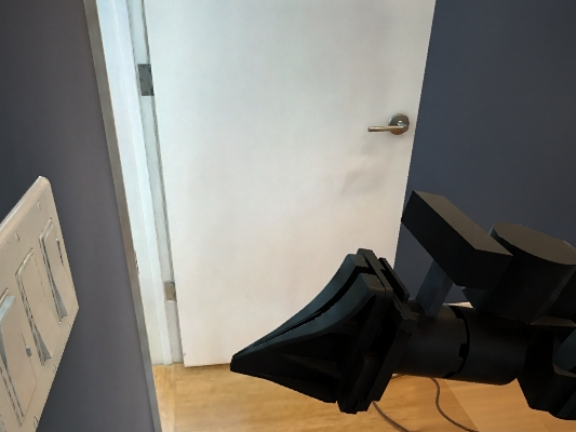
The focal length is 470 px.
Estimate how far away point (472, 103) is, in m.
1.69
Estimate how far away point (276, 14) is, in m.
1.30
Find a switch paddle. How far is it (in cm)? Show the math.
Position in the image: (62, 292)
Endpoints: (48, 229), (69, 311)
Size in pixels = √((69 - 48)² + (311 - 229)²) = 85 px
True size ≈ 6.1 cm
Distance = focal length × true size / size in pixels = 470 × 6.1 / 85 = 33.7 cm
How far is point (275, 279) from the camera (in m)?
1.73
